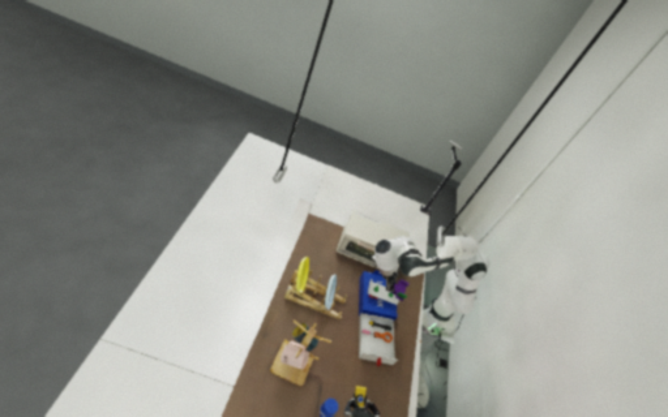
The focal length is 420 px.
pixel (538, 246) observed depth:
2.56 m
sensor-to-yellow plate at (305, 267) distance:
2.20 m
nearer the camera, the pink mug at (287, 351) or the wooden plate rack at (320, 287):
the pink mug
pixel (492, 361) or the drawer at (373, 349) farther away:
pixel (492, 361)
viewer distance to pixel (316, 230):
2.56 m
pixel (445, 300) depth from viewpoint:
2.33 m
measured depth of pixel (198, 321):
1.97 m
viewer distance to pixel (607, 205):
2.10 m
